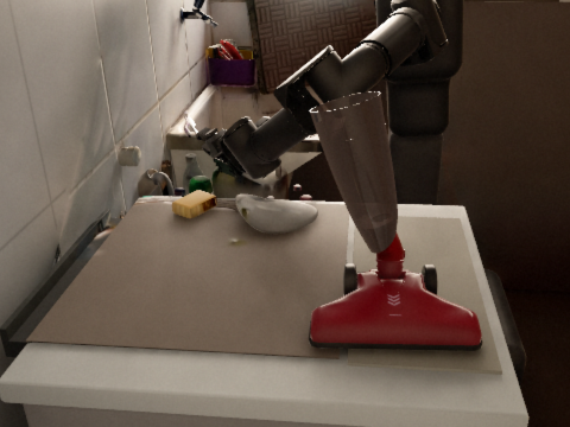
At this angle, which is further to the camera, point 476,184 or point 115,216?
point 476,184

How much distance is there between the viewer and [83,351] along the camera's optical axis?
2.832 ft

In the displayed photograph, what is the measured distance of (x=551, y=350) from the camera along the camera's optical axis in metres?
2.092

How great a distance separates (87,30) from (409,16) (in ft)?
2.070

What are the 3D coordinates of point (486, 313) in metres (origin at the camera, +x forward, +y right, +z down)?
(0.906, 0.295, 0.147)

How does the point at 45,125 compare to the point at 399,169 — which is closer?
the point at 45,125

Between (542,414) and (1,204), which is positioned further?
(542,414)

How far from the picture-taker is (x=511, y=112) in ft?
6.973

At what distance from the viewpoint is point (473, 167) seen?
223.1 centimetres

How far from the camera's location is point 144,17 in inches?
58.78

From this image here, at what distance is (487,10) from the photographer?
6.530 ft

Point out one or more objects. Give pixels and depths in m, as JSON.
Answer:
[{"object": "yellow block", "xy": [207, 201], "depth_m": 1.229}, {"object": "flat grey-brown mat", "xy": [172, 257], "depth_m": 1.078}, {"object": "whitish-grey half-dome", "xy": [266, 211], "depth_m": 1.168}, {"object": "tap", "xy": [195, 11], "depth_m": 1.769}, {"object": "red stick vacuum", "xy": [368, 318], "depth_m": 0.839}, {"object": "purple basket", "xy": [228, 70], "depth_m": 2.051}]

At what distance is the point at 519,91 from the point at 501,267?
0.694 m

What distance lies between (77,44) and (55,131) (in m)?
0.183

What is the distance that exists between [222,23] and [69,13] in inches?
41.49

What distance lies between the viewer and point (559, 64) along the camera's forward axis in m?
2.036

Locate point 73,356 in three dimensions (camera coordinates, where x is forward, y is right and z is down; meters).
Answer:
(0.855, -0.287, 0.194)

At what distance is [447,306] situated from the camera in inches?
33.73
